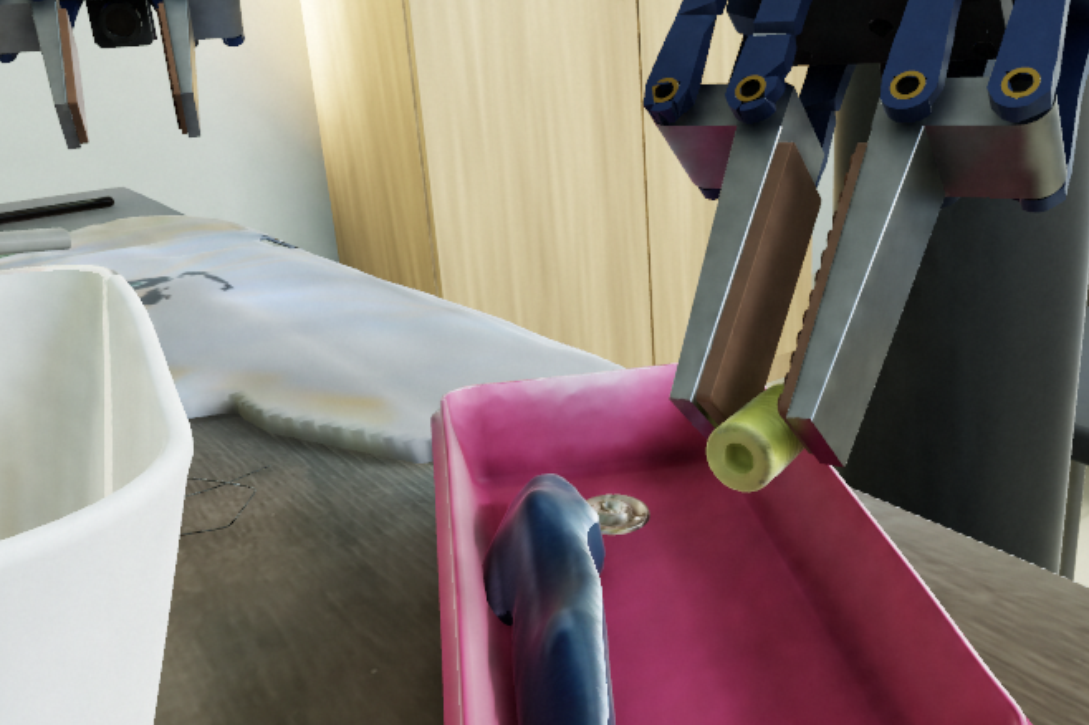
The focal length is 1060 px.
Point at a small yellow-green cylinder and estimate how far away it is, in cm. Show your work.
Position in the image: (737, 460)
Endpoints: (735, 412), (781, 469)
Apparent span = √((781 - 735)² + (469 - 412)²) = 73 px
True span ≈ 1.3 cm
Depth = focal length · true span / apparent span = 1060 · 1.3 / 73 = 18.9 cm
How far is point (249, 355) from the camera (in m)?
0.43
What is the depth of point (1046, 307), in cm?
63.0
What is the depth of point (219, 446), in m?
0.36
